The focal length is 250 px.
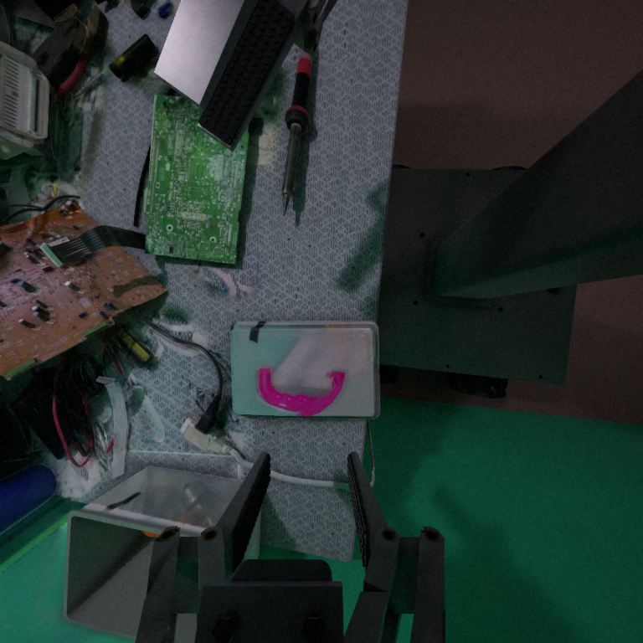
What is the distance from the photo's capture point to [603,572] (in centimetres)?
32.2

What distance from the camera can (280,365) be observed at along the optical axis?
0.275 m

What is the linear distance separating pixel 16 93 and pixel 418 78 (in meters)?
1.225

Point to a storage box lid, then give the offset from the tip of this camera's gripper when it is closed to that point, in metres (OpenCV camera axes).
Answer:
(267, 354), offset (-0.051, -0.074, 0.086)

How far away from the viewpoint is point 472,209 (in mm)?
665

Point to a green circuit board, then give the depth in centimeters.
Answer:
(205,225), 29.2 centimeters

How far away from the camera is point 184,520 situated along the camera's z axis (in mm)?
238

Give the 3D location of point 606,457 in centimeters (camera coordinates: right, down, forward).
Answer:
(72.3, 34.5, 62.6)

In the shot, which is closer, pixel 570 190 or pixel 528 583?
pixel 570 190

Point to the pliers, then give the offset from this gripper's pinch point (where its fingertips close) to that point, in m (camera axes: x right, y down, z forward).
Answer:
(92,28), offset (-0.281, -0.482, 0.122)

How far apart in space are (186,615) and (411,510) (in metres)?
0.326

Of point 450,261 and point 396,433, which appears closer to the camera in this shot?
point 450,261

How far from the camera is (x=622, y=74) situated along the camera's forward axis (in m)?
0.880

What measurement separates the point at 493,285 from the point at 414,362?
12.14 inches

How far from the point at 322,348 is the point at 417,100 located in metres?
1.204

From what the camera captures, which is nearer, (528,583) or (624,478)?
(528,583)

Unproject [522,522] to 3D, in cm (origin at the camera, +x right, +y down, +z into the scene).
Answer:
(32.3, 32.3, 39.6)

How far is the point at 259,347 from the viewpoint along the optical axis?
27.8 cm

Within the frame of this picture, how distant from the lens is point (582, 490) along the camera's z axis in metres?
0.489

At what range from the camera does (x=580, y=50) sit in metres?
0.896

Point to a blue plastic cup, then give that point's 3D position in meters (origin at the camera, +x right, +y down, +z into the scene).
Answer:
[18, 496], at (-0.368, 0.213, 0.300)
